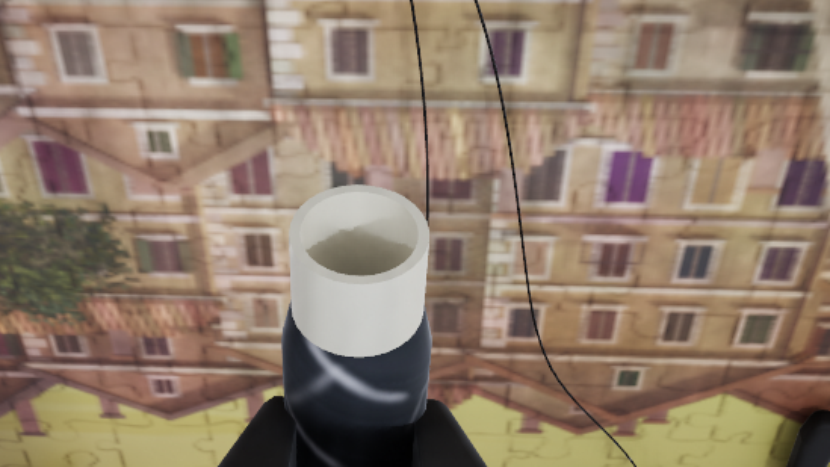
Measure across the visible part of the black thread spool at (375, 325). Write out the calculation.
True size ≈ 1.3 cm
Endpoints: (284, 325), (429, 325)
Size in pixels = 429 - 284 = 145 px
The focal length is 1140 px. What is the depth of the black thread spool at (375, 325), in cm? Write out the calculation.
Distance from the camera = focal length · true size / size in pixels = 1140 · 1.3 / 145 = 10.2 cm
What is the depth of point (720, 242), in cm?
17.2
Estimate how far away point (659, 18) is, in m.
0.15
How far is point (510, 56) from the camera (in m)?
0.15
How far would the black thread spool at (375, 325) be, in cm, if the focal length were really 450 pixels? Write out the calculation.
Distance from the camera = focal length · true size / size in pixels = 450 · 1.3 / 145 = 4.0 cm
